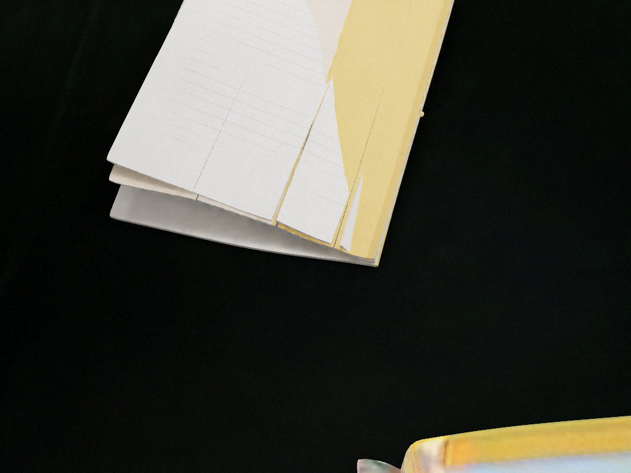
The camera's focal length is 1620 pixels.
is the spot at (196,212) closer than 20 inches to the camera
Yes or no?
=> no
Depth to the spot at (548,24), please. (Unit: inches)
=> 39.3 inches
What distance is the spot at (468,347) from the camera at in inches?
=> 33.5 inches
Work out how far the spot at (4,43) is from the spot at (145,318). (Unit: inches)
=> 9.2 inches
what depth is the spot at (285,230) at
(Unit: inches)
=> 34.6 inches
